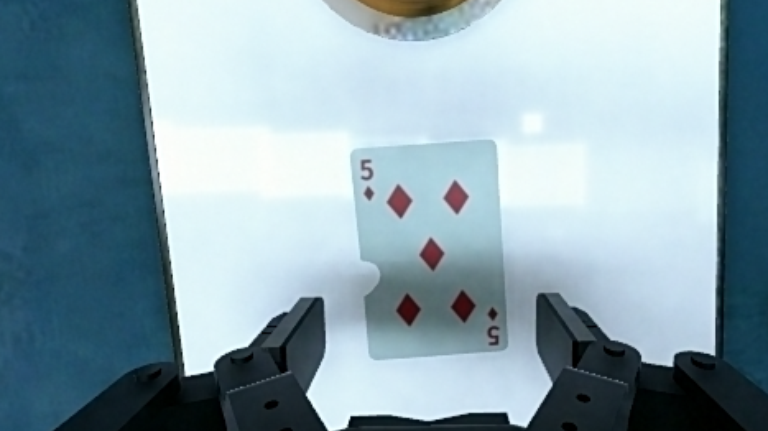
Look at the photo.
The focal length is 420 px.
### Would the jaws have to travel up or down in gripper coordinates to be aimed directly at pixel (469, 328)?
down

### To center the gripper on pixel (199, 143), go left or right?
left

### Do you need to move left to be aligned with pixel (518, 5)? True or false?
false

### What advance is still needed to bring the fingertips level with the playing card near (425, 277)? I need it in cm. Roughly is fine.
2 cm

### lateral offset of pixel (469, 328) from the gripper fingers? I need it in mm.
15 mm right

